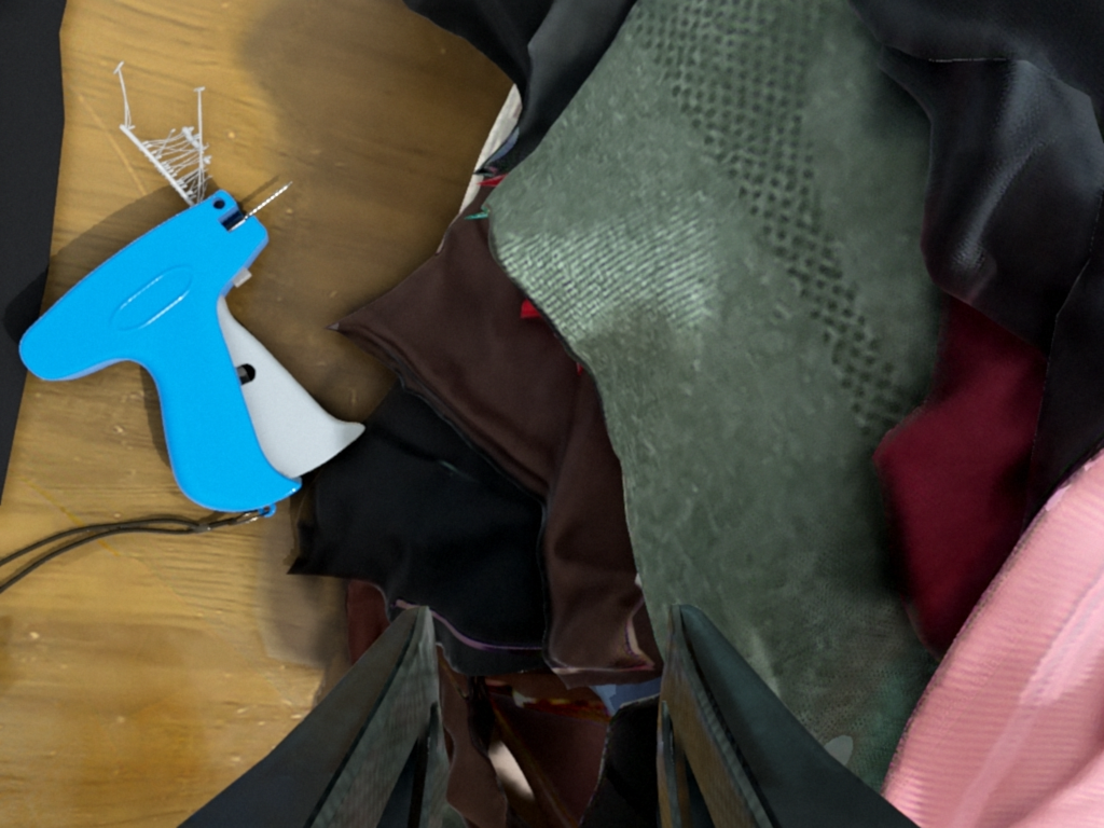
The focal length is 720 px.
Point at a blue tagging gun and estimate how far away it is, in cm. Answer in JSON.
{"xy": [165, 281], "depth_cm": 29.8}
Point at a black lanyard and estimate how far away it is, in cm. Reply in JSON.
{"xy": [202, 527], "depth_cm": 32.7}
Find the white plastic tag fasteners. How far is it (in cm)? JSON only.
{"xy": [141, 146], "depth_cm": 29.0}
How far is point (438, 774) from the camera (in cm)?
9.1
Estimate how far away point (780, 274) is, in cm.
19.1
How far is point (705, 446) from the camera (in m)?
0.205
